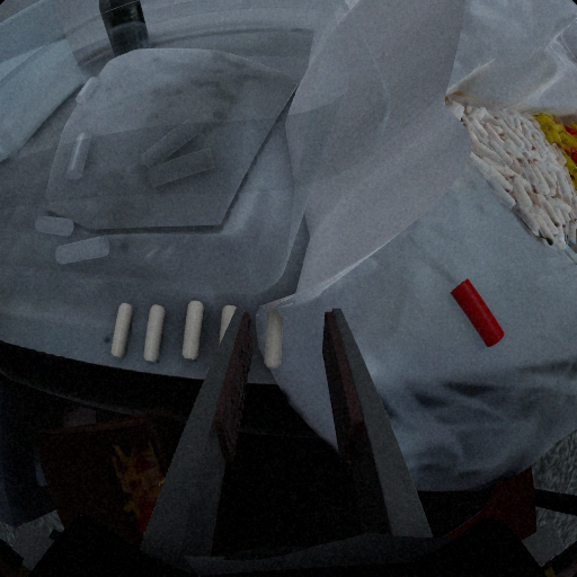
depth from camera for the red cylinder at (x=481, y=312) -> 5.5 in
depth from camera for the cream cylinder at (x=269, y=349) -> 5.4 in
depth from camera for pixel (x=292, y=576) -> 0.4 in
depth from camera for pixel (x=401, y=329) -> 5.9 in
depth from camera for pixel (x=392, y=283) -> 6.3 in
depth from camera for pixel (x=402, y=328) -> 5.9 in
